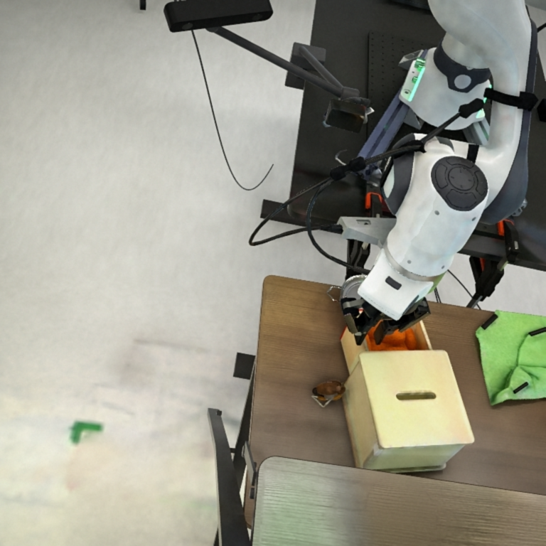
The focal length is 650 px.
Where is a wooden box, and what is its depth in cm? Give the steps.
Pixel: (402, 411)
Edges: (403, 350), (411, 472)
Span in the image = sqrt((411 - 403)**2 + (472 - 350)**2) = 122 px
Actual span ~ 18.9 cm
Depth = focal length * actual span / span in the image = 650 * 18.9 / 122 = 100.7 cm
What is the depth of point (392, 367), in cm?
98.7
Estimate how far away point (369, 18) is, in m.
1.659
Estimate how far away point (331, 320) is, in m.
1.155
